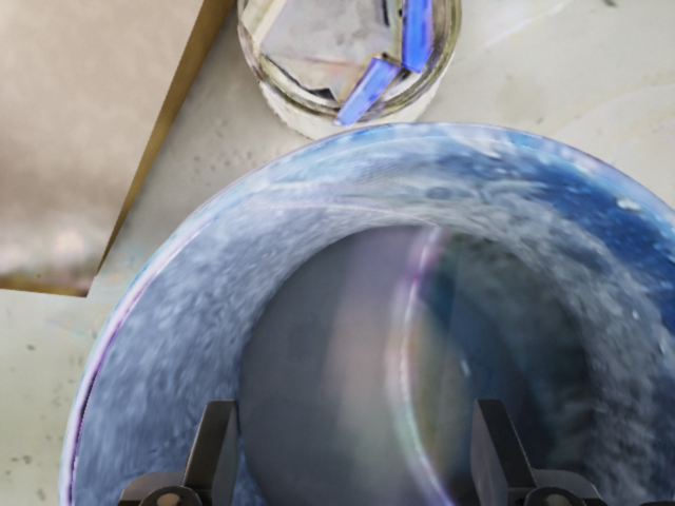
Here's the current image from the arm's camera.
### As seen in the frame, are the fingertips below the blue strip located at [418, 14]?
Yes

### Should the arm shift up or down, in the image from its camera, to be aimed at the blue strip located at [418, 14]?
Up

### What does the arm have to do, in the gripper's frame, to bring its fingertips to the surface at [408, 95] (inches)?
1.8 in right; 2.5 in up; 12.5 in forward

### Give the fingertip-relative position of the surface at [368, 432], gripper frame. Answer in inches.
0.6 in right; 5.3 in down; 8.2 in forward

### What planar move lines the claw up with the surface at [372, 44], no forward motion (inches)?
0.8 in right; 3.8 in up

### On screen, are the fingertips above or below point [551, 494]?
Above

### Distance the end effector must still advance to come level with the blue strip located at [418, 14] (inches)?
12.6 in

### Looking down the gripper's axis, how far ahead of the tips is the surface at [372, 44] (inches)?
12.7 in

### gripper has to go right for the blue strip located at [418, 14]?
Yes

